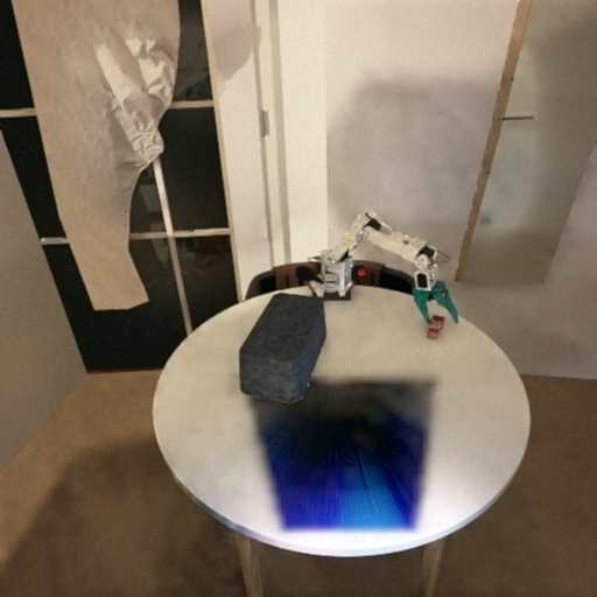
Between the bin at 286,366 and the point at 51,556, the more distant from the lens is the point at 51,556.
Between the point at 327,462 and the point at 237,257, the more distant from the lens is the point at 237,257.
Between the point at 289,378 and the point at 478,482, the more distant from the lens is the point at 289,378.
